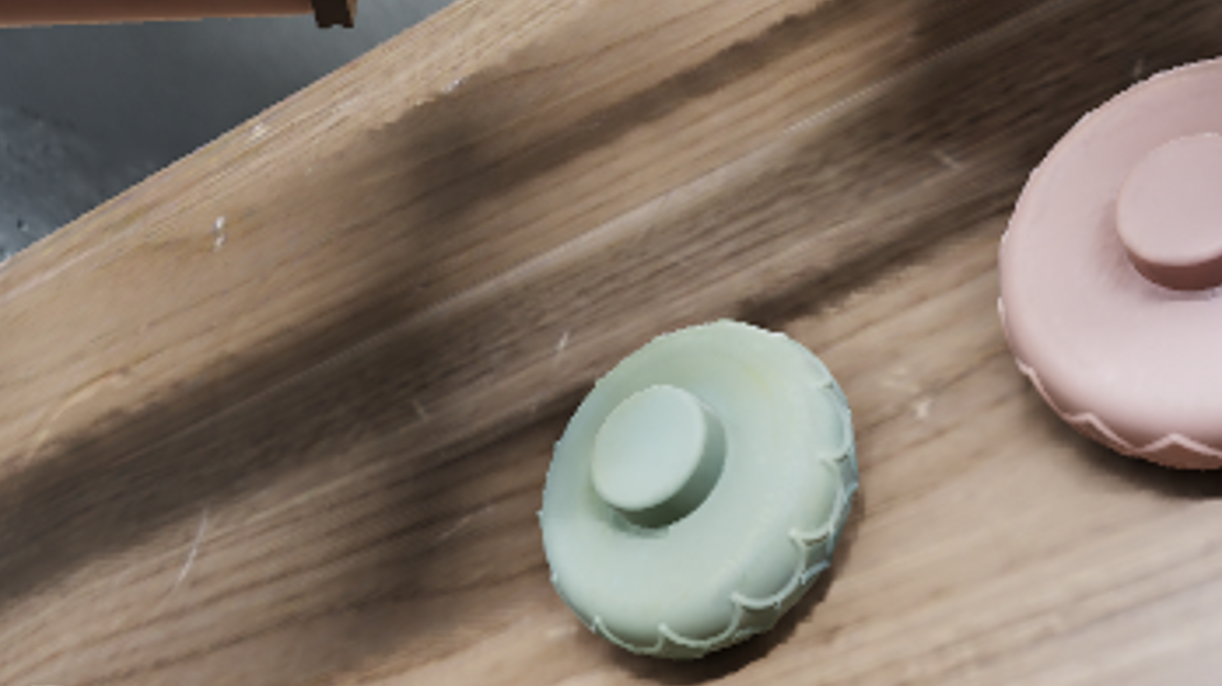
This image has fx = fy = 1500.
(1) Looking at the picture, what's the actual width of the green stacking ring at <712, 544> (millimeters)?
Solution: Approximately 64 mm
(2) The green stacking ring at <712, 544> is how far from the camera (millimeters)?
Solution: Approximately 263 mm
